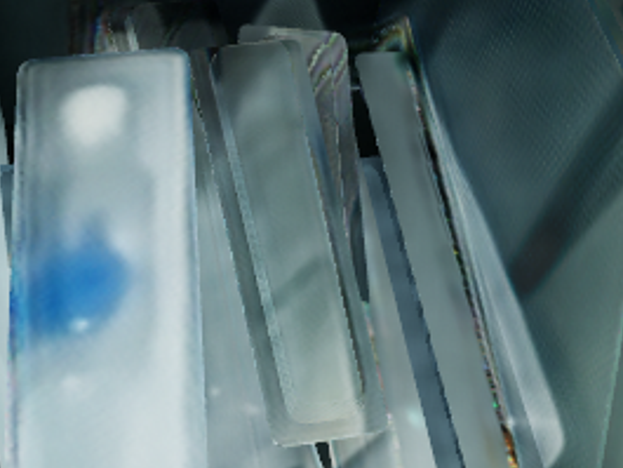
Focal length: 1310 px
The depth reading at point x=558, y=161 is 10.8 inches.
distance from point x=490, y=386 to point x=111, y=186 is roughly 5.4 inches
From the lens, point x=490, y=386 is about 11.7 inches away.
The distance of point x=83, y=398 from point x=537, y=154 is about 5.6 inches.
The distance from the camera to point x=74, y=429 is 6.6 inches.
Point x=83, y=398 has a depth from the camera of 6.7 inches.
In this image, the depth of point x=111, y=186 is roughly 7.3 inches.
